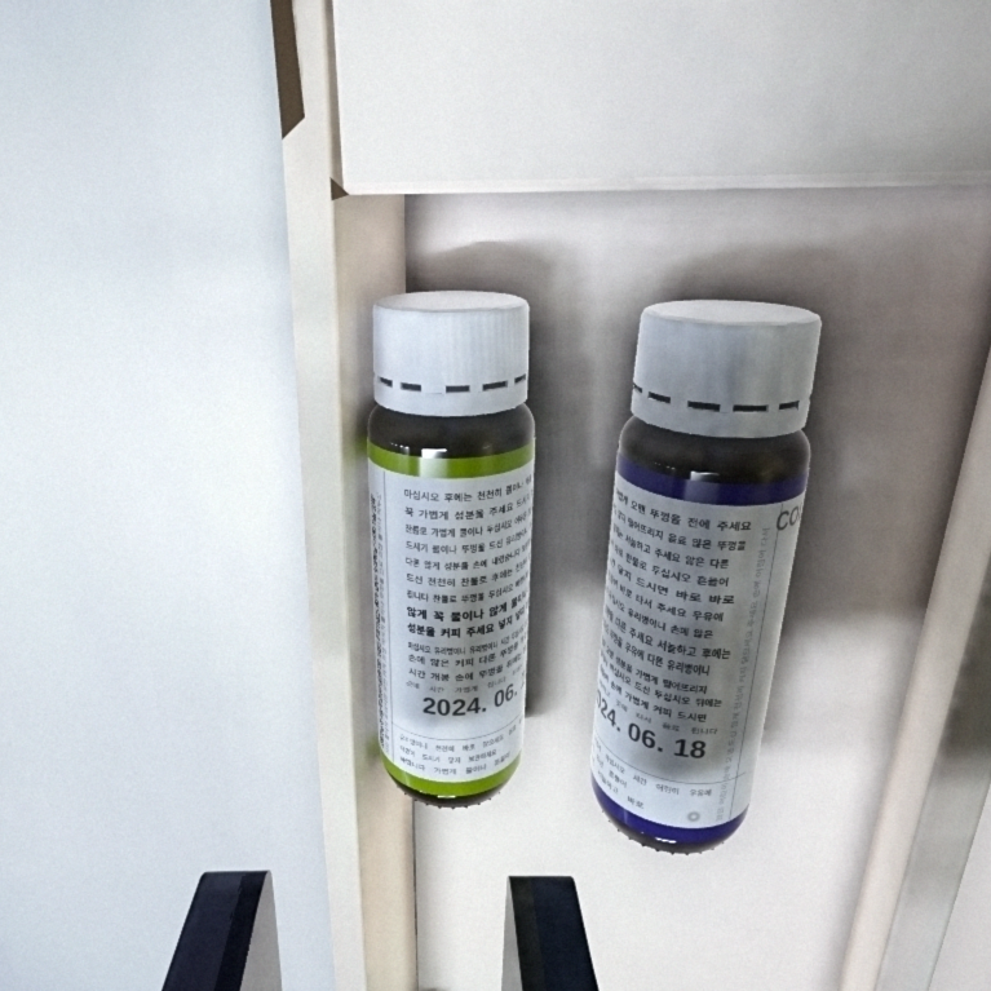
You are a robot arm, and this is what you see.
In the gripper's frame of reference, is the bottle at (482, 549) up or down from the jaws' axis, and how much? Say it as you would aloud.
up: three centimetres
Determine how far the end effector tips are from the navy banded bottle at (666, 615). Say it as you would aloud.
five centimetres
Work out how far the bottle at (482, 549) is from the camera's viewpoint. Say it as you would aloud.
eleven centimetres
Determine if the end effector, advanced 1.8 centimetres along its pointing direction, would still be short of pixel (425, 153). Yes or no?
yes
Is the target, the bottle at (482, 549), left or right of where the fingers are?
right
Would moving the gripper 3 centimetres in its pointing direction leave it still before pixel (521, 238)? Yes or no?
yes
